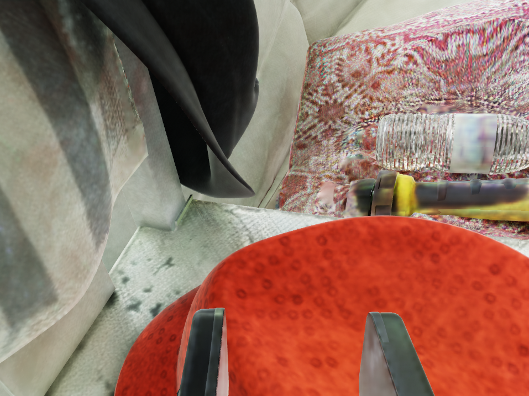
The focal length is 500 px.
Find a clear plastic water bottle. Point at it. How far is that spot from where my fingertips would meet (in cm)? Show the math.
Where the fingertips would meet: at (296, 349), depth ≈ 10.6 cm
Clear plastic water bottle: at (516, 142), depth ≈ 51.4 cm
Forward = object depth - fingertip depth = 51.4 - 10.6 = 40.8 cm
Right of the fingertips ≈ 25.2 cm
Down from the fingertips ≈ -8.8 cm
Distance = √(forward² + right² + down²) = √(40.8² + 25.2² + (-8.8)²) = 48.8 cm
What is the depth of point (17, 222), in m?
0.184
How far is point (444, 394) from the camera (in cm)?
17.1
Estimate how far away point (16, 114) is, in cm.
18.2
